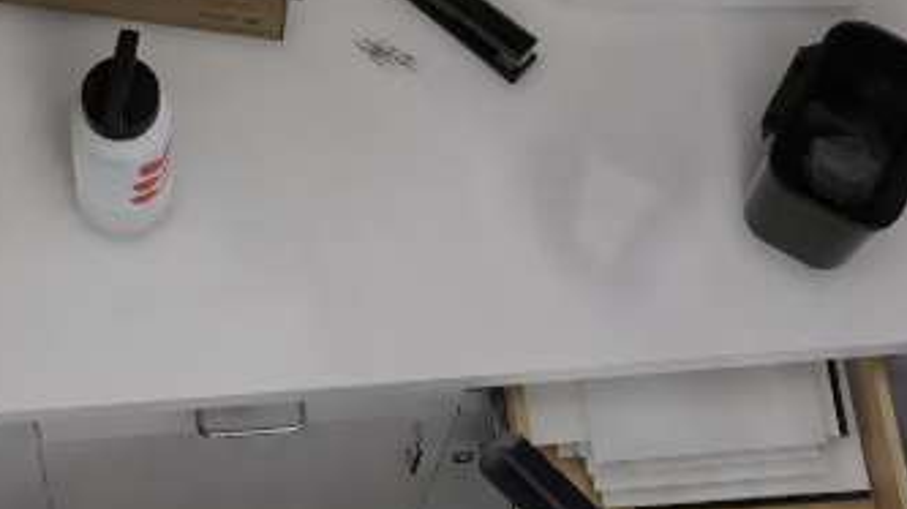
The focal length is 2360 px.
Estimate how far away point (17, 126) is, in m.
2.317
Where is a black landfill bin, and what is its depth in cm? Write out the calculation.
Location: (859, 93)
Edges: (787, 255), (897, 35)
Apparent size = sqrt((897 - 787)^2 + (255 - 35)^2) = 246 px
Physical size: about 23.0 cm
Depth = focal length * physical size / apparent size = 2360 * 23.0 / 246 = 220.7 cm
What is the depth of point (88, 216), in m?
2.258
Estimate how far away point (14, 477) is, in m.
2.499
